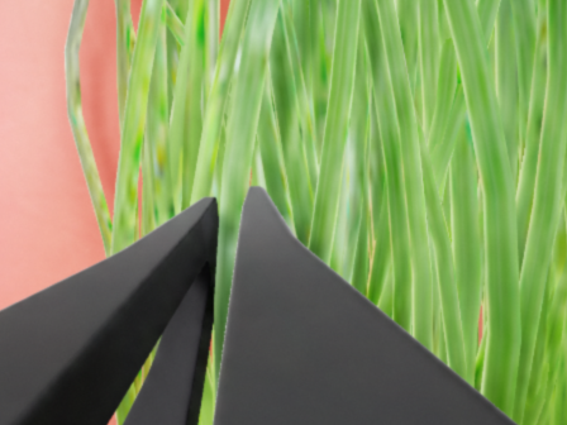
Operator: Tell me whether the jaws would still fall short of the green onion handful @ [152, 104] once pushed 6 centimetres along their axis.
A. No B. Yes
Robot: A
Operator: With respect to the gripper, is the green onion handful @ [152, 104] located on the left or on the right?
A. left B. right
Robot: A
